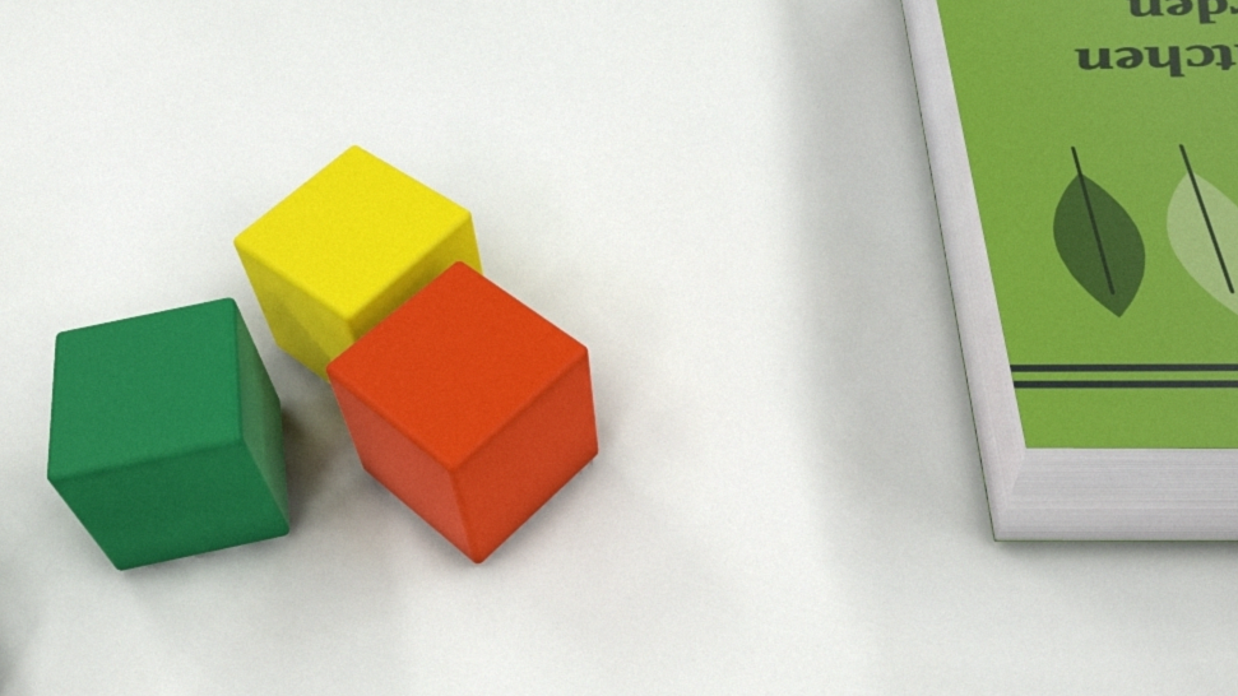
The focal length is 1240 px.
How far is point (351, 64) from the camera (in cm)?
47.4
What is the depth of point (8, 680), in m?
0.33
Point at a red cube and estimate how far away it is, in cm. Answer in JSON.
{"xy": [506, 404], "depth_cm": 31.0}
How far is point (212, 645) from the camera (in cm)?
33.2
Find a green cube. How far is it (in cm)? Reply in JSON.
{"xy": [190, 472], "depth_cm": 31.8}
